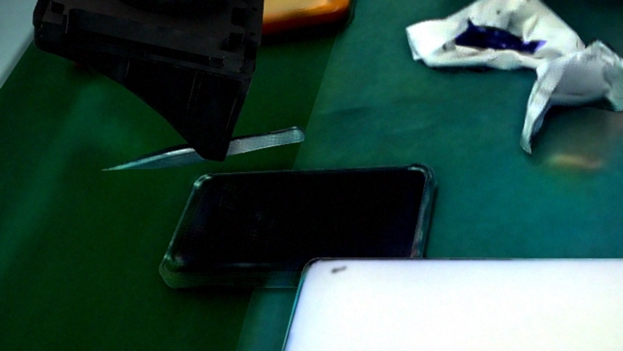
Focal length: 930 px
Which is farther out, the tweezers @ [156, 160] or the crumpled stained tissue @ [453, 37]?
crumpled stained tissue

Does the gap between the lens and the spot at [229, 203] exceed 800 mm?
No.

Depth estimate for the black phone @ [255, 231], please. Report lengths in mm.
527

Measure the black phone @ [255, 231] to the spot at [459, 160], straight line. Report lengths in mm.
124

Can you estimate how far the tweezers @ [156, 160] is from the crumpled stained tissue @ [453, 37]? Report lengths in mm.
218

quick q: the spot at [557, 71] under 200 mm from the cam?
No.

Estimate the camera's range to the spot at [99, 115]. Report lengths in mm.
679

